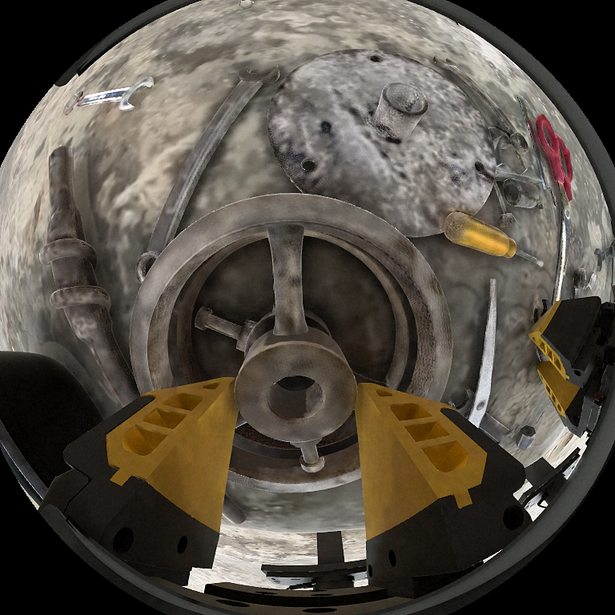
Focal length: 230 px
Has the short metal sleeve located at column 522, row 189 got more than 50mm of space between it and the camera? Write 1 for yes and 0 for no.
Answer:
1
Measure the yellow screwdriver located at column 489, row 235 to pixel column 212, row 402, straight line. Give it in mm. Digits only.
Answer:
157
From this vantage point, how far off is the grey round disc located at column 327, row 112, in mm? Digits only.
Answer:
105
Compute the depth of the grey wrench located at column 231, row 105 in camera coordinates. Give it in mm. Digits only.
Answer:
103
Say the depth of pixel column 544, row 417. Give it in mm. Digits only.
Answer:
156
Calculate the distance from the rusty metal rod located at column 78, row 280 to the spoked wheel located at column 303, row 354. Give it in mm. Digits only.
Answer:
150
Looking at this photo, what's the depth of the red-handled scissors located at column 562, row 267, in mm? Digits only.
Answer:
120
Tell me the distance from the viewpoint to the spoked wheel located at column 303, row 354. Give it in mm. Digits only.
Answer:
78
